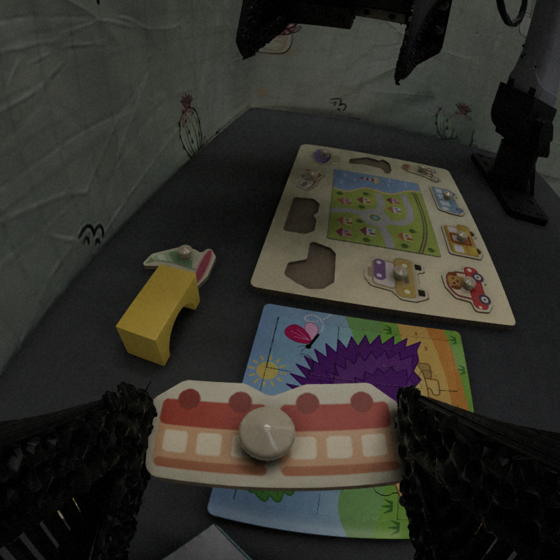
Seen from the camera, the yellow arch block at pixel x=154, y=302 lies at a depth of 7.9 inches.
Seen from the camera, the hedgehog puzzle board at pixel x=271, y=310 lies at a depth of 9.2 inches.
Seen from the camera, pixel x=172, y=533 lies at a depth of 5.2 inches.
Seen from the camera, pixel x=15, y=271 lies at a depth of 7.2 inches.
